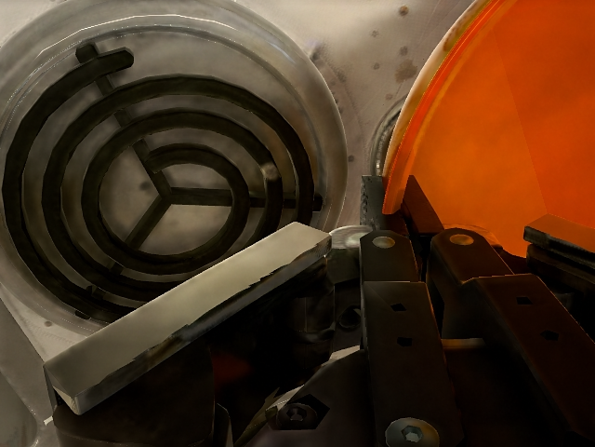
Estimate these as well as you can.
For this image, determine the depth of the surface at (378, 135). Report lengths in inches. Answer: 9.2 in
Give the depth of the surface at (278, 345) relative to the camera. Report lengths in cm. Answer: 12.8 cm
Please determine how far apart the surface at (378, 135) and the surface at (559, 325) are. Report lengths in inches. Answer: 5.9 in
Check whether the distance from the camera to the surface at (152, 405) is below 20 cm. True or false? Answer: True
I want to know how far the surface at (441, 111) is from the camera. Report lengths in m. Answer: 0.183 m
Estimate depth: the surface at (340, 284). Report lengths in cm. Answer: 12.3 cm
